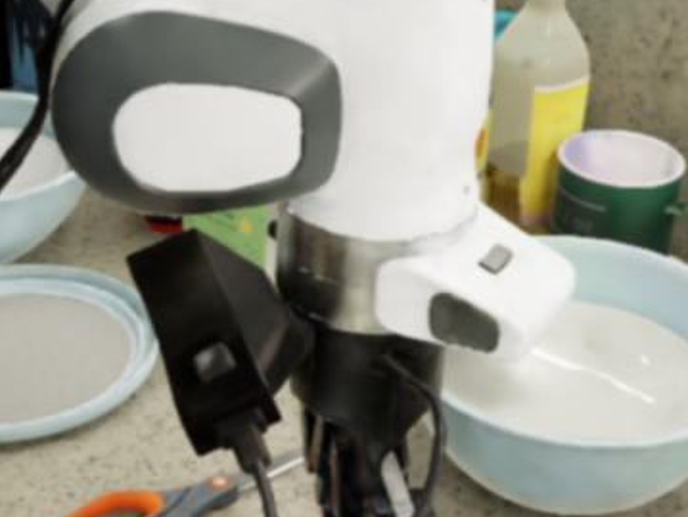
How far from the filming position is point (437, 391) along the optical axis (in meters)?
0.671

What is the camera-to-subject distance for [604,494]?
77.0cm

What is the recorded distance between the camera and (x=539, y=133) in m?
1.016

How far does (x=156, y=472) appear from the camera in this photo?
0.861 m

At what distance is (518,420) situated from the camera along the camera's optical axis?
862 millimetres

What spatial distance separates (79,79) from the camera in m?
0.554

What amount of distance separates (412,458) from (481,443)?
4.59 inches

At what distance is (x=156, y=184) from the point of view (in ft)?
1.850

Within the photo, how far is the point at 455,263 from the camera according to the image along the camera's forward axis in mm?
611

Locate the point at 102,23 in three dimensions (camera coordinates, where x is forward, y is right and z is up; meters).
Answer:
(0.552, -0.091, 0.089)

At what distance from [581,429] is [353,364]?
261mm

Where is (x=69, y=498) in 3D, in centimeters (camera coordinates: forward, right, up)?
(83.9, -15.4, -13.5)

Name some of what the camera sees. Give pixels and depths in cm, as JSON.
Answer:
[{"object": "large light blue bowl", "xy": [501, 468], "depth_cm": 77.4}]
